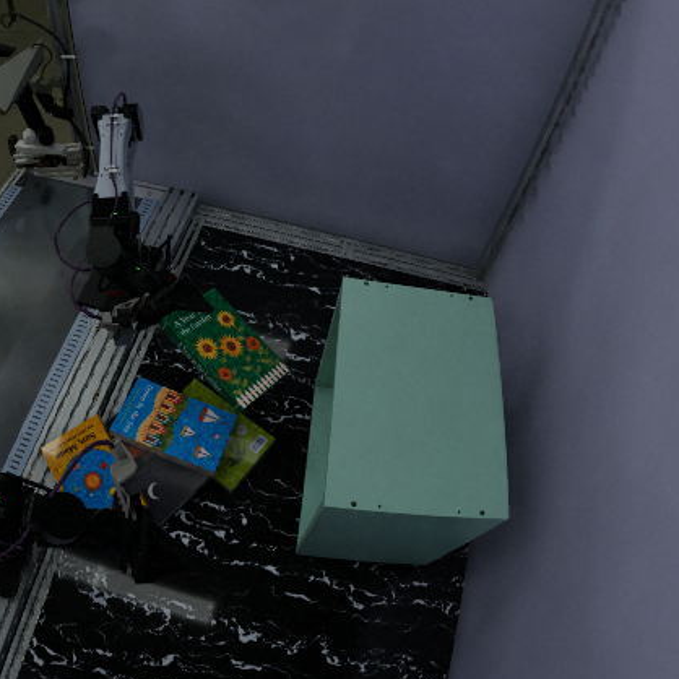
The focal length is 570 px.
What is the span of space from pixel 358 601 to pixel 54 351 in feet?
2.532

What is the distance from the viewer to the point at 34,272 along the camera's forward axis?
45.98 inches

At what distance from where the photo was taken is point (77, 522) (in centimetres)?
57.7

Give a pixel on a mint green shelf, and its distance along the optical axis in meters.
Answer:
(389, 345), 0.797 meters

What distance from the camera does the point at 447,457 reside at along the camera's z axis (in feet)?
2.367

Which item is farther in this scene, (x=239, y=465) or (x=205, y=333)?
(x=239, y=465)

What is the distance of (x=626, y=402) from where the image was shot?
24.59 inches

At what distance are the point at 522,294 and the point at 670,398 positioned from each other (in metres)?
0.592

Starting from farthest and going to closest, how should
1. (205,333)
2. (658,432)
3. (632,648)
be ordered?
(205,333) > (658,432) > (632,648)

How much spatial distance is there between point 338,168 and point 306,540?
0.787 m

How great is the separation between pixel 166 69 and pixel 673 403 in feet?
3.596

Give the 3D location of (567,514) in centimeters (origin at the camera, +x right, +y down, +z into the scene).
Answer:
(30.3, 23.5, 69.5)

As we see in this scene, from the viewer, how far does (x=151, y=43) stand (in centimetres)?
101.1

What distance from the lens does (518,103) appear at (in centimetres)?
99.7

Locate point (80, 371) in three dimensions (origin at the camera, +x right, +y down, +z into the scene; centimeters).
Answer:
(-52.0, 7.3, 106.9)

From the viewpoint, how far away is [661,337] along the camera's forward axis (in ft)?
1.883

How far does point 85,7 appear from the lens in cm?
94.7

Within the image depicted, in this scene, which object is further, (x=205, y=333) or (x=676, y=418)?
(x=205, y=333)
